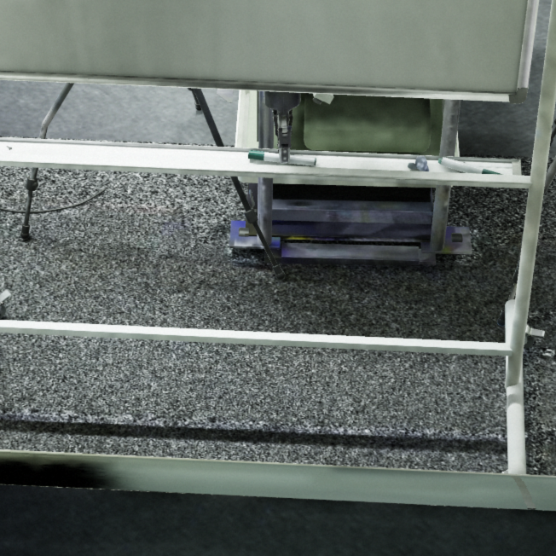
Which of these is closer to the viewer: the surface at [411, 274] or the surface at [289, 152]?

The surface at [289, 152].

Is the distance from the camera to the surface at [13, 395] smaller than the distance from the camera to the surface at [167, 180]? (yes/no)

Yes.

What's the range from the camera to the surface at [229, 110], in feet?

15.5 feet.

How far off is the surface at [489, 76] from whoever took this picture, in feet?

10.7 feet.

